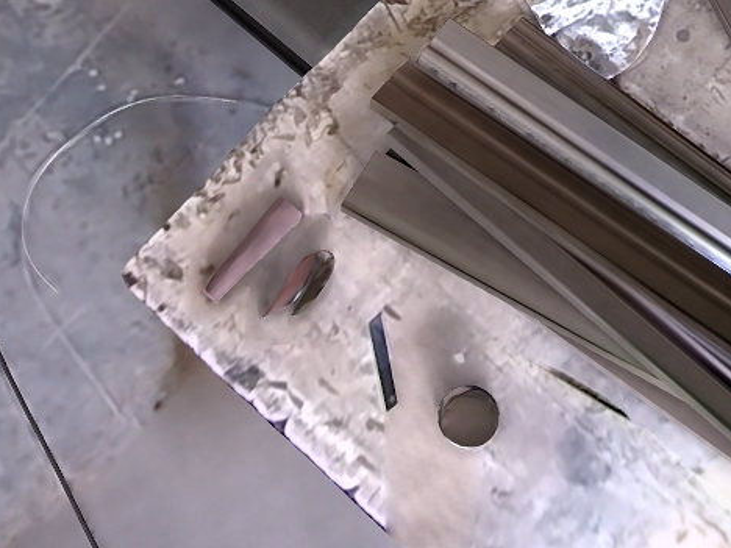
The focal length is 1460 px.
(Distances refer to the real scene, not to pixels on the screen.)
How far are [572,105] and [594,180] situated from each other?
0.281 ft

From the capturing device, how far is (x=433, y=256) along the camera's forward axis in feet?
5.027

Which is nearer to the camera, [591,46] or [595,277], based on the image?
[595,277]

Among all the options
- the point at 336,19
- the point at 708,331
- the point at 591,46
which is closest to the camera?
the point at 708,331

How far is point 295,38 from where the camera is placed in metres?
2.332

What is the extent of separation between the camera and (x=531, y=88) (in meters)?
1.576

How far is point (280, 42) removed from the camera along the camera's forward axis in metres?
2.412

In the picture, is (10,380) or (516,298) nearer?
(516,298)

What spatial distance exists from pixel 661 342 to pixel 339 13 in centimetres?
103.0

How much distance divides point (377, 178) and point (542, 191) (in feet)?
0.579

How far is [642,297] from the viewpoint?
4.913 feet

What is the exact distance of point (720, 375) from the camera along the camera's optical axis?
4.831ft

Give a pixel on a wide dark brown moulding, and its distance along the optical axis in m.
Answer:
(524, 161), 1.543 m

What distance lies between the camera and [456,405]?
5.041 feet

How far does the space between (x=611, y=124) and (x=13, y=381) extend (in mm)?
1227

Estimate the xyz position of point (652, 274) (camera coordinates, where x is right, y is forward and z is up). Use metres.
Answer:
(0.294, 1.498, 0.000)

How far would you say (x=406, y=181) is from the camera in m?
1.557

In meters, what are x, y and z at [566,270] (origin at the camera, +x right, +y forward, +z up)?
(0.207, 1.505, 0.003)
